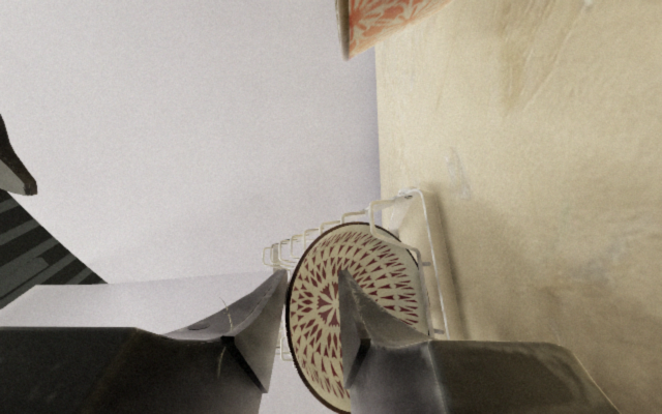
(1) State the distance between the gripper fingertips and the white wire dish rack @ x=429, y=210. Give it in centimetres. Roughly is fine.
Solution: Estimated at 9 centimetres.
